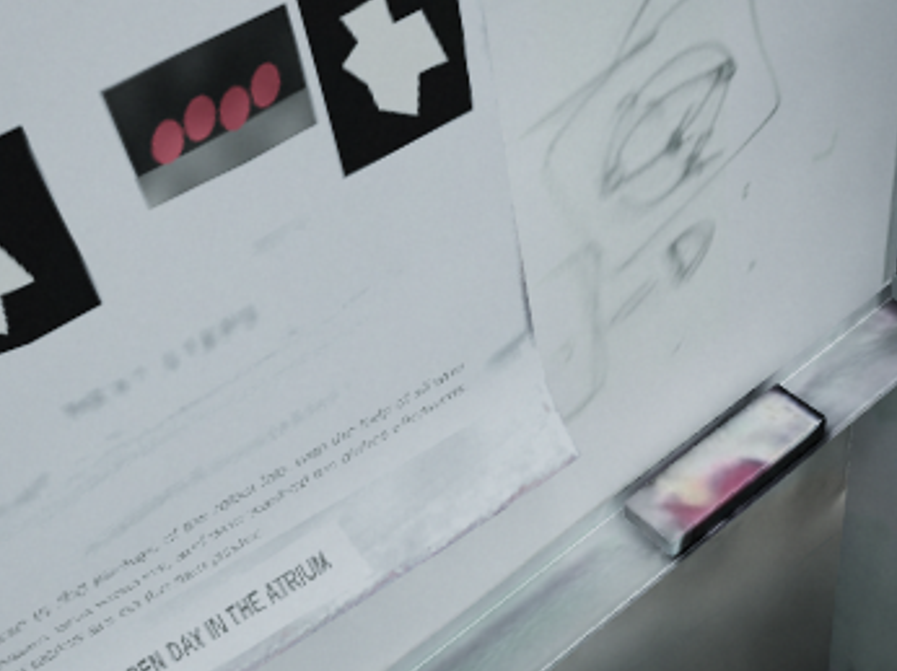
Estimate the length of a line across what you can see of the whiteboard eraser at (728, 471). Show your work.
True size ~ 4.7 cm
Edge pixels: (703, 440), (747, 494)
Size in the image = sqrt((747 - 703)**2 + (494 - 440)**2) = 70 px
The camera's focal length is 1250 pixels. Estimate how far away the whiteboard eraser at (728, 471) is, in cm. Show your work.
Distance = focal length * true size / size in the image = 1250 * 4.7 / 70 = 83.9 cm
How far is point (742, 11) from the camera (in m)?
0.639
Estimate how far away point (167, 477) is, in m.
0.516
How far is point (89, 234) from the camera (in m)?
0.434
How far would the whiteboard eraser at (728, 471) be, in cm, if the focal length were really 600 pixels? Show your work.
Distance = focal length * true size / size in the image = 600 * 4.7 / 70 = 40.3 cm
